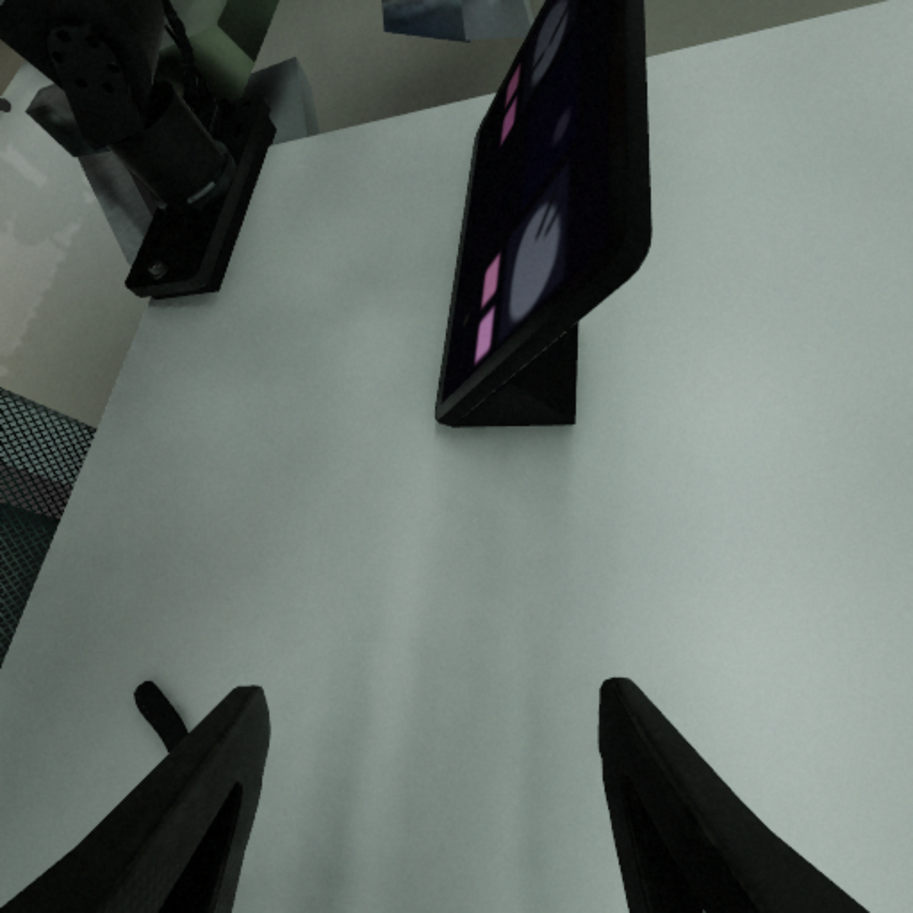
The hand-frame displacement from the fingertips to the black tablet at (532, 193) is 0.043 m to the right, 0.088 m up and 0.181 m forward.
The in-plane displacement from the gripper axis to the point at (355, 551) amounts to 0.044 m to the left and 0.078 m down.
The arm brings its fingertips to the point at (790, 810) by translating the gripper 0.122 m to the right, 0.103 m down and 0.029 m forward.
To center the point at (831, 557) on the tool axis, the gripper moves 0.157 m to the right and 0.041 m down.
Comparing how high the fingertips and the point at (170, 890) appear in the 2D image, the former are higher.
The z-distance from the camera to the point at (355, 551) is 0.259 m.
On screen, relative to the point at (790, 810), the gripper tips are higher.
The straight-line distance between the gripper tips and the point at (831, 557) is 0.185 m.
